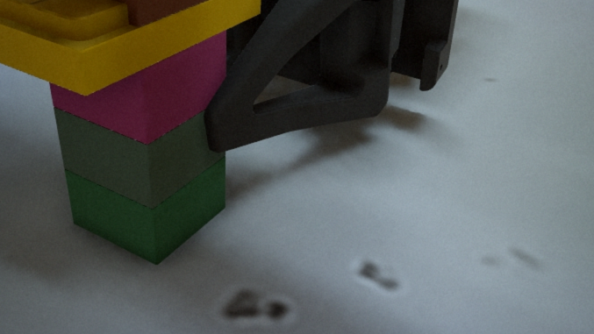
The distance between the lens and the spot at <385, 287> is 0.161 metres.
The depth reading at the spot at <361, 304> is 0.155 metres.
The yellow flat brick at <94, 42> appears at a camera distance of 0.117 metres.
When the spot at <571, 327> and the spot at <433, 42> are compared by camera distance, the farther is the spot at <433, 42>.
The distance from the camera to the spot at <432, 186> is 0.202 metres.
